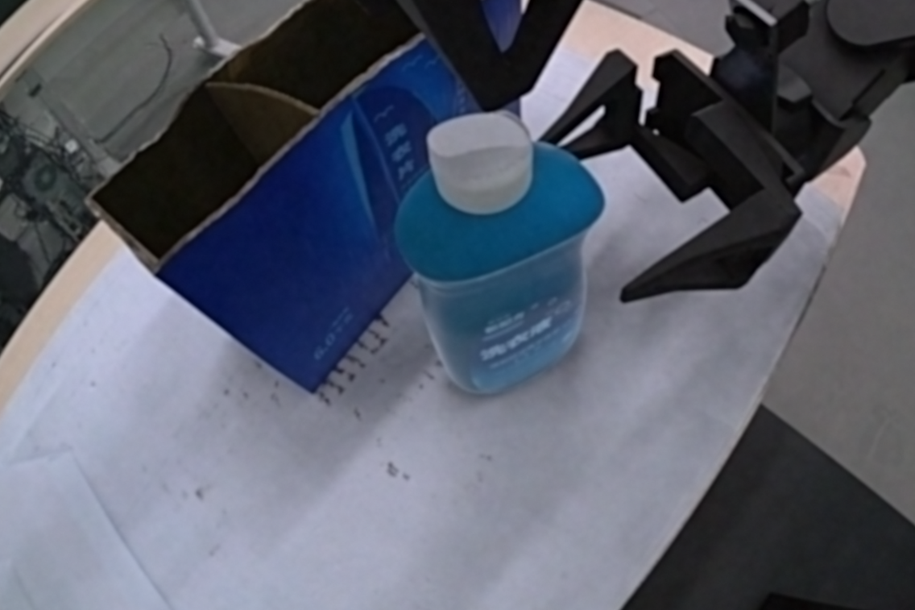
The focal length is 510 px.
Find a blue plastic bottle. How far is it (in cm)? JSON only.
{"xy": [485, 285], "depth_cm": 18.4}
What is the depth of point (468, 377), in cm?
27.3
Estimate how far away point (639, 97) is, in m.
0.25
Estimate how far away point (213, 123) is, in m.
0.24
